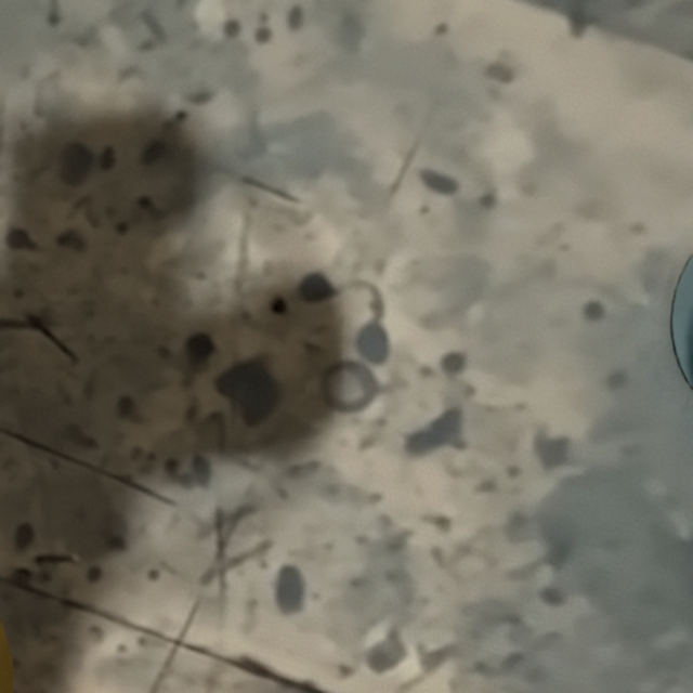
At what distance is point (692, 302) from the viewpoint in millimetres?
350

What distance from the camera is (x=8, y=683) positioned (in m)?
0.086

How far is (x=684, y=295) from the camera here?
350 millimetres

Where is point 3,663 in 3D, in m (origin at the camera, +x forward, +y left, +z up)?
(0.085, 0.036, -0.034)

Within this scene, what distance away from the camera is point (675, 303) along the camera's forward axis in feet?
1.148

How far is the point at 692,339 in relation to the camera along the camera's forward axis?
35.1 cm

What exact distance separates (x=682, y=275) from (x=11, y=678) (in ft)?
1.071

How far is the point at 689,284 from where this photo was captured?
34.9cm

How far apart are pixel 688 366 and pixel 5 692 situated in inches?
12.80

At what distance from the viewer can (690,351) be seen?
1.151 ft

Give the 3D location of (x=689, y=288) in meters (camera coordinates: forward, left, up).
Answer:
(0.349, -0.149, 0.025)

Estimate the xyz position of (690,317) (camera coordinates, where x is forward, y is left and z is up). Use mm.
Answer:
(350, -150, 13)

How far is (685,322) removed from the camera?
350 mm

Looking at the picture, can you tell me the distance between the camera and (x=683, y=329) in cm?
35.0

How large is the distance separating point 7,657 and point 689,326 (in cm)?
32.6
